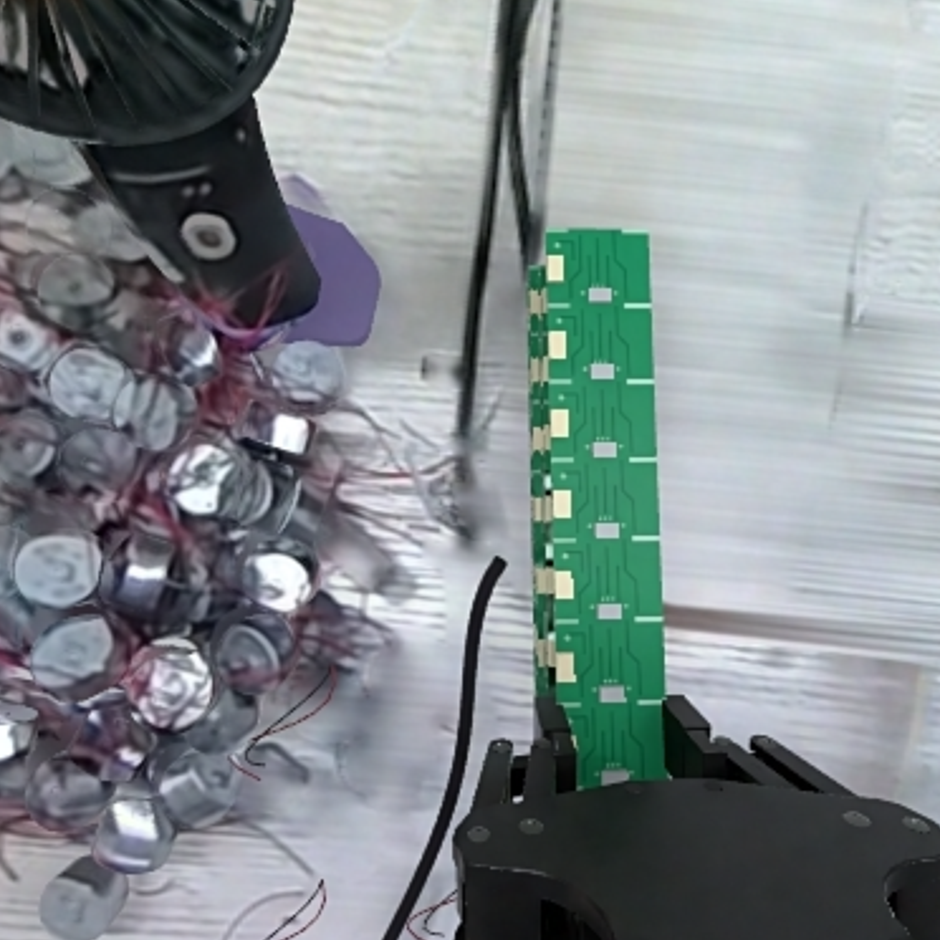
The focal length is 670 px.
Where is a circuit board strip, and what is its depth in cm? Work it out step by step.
Pixel: (625, 703)
Opposite edges: (550, 509), (659, 506)
Size in pixels = √((659 - 550)² + (509 - 506)²) = 109 px
True size ≈ 3.2 cm
Distance from the camera = focal length · true size / size in pixels = 670 · 3.2 / 109 = 19.7 cm
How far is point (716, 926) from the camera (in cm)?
9.7
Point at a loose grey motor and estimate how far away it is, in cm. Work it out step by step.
Pixel: (140, 850)
Opposite edges: (98, 825), (171, 849)
Size in pixels = √((171 - 98)² + (849 - 825)²) = 77 px
True size ≈ 2.3 cm
Distance from the camera = focal length · true size / size in pixels = 670 · 2.3 / 77 = 20.0 cm
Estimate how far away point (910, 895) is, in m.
0.112
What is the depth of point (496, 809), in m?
0.127
